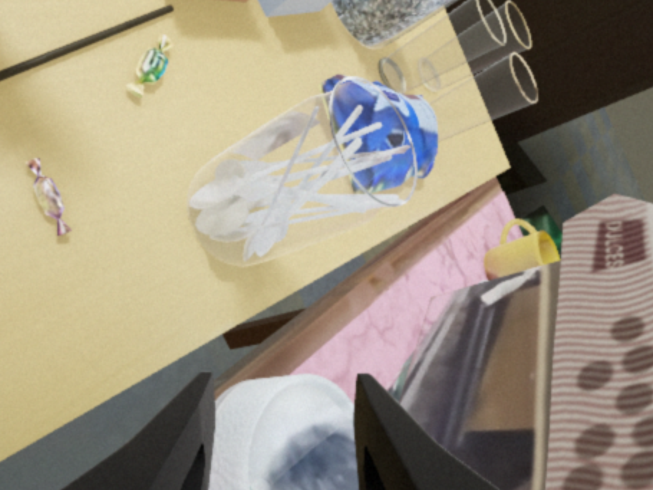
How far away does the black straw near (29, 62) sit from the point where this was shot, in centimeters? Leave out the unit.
31.6

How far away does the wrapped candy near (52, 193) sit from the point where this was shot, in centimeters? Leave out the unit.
30.3

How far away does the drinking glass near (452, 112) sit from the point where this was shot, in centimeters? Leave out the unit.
67.2

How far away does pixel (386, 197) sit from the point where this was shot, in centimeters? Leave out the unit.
33.1

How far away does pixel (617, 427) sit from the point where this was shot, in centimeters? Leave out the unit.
31.0

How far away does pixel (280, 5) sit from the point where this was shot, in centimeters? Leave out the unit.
51.5

